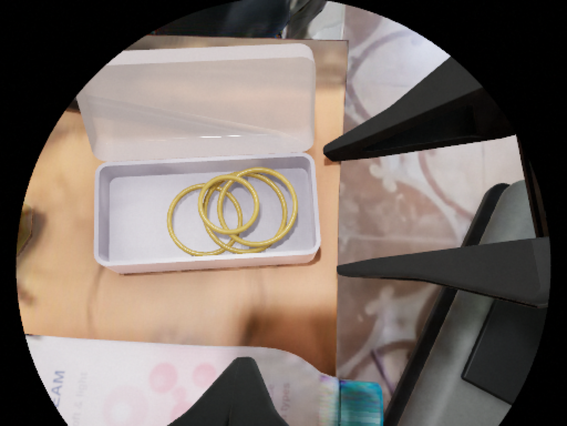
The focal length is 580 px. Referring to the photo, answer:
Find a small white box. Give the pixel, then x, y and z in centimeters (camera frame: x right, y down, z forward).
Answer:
[208,232], at (-2.9, 0.8, 22.3)

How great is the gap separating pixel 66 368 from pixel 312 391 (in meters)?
0.093

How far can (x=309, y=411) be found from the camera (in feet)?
0.663

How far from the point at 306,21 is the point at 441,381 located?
0.522 metres

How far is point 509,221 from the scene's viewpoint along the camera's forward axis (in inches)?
34.35

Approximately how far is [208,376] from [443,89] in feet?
0.436

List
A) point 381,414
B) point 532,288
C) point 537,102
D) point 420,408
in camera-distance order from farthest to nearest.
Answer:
point 420,408
point 381,414
point 532,288
point 537,102

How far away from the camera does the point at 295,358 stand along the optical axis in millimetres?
215

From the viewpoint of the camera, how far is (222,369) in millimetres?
214

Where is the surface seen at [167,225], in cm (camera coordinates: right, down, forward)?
(-4.5, 0.5, 22.5)

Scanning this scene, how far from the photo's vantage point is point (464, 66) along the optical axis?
0.017m

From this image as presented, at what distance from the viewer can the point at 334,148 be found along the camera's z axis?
0.746 feet

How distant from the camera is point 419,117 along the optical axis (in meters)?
0.206

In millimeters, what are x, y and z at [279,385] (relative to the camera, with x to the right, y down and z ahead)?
(-1, 63, 209)

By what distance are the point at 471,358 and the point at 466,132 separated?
2.130 feet

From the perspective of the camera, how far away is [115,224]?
23.0 cm

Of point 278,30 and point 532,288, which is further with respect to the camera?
point 278,30

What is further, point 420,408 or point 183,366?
point 420,408
